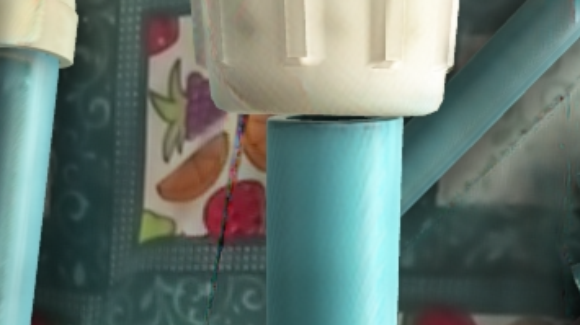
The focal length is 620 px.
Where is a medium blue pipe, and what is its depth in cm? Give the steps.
Position in the image: (446, 141)
Edges: (466, 63), (509, 106)
Size in pixels = sqrt((509 - 466)^2 + (106 - 63)^2) = 61 px
Real size ≈ 2.0 cm
Depth = focal length * real size / size in pixels = 620 * 2.0 / 61 = 20.3 cm
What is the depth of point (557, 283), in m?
0.22
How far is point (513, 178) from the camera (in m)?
0.22
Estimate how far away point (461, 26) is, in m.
0.22
